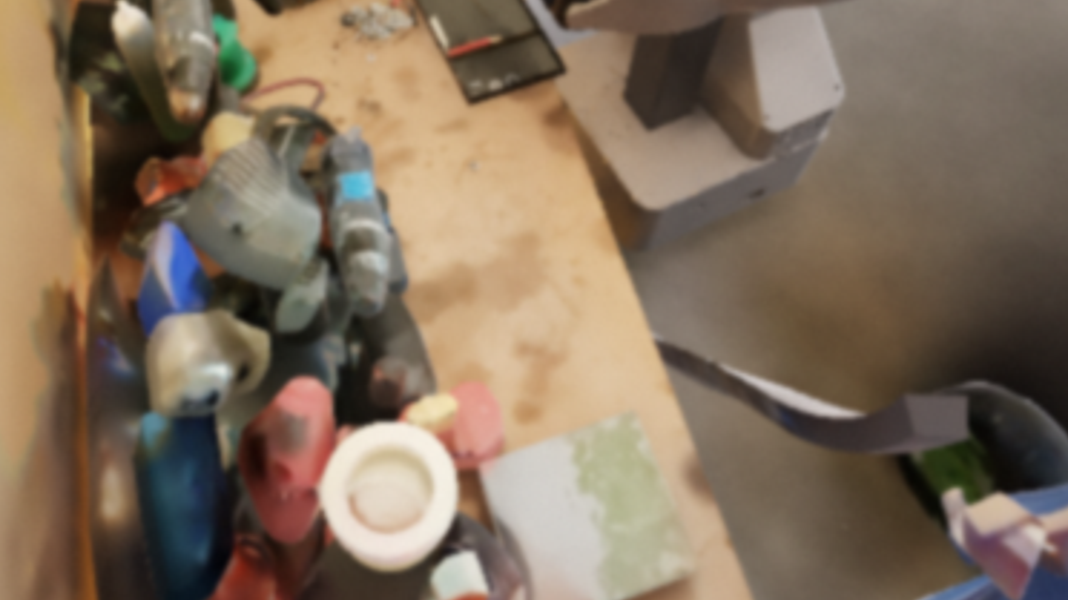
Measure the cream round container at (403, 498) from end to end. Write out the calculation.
Physical size ≈ 7.6 cm
Endpoints: (347, 492), (432, 492)
Size in the image = 432 − 347 = 85 px
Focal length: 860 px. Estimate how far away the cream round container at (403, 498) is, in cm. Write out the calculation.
Depth = focal length × physical size ÷ size in the image = 860 × 7.6 ÷ 85 = 76.9 cm
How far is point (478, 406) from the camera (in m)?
0.94
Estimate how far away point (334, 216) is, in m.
0.91
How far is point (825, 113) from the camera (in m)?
1.83
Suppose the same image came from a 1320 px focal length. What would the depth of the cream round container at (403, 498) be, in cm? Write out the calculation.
Depth = focal length × physical size ÷ size in the image = 1320 × 7.6 ÷ 85 = 118.0 cm
